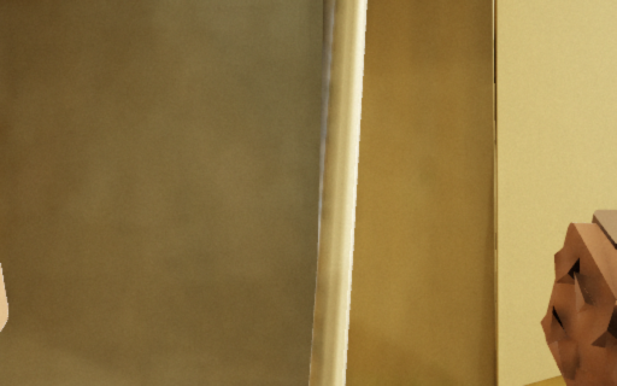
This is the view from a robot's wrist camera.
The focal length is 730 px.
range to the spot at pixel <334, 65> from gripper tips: 1.1 in
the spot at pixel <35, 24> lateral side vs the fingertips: left
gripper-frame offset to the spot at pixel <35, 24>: left: 4.1 in, down: 1.3 in, forward: 9.2 in
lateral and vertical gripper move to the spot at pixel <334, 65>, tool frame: right: 0.2 in, up: 0.4 in
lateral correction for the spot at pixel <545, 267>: right
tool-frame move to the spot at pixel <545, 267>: right: 5.8 in, down: 7.9 in, forward: 12.7 in
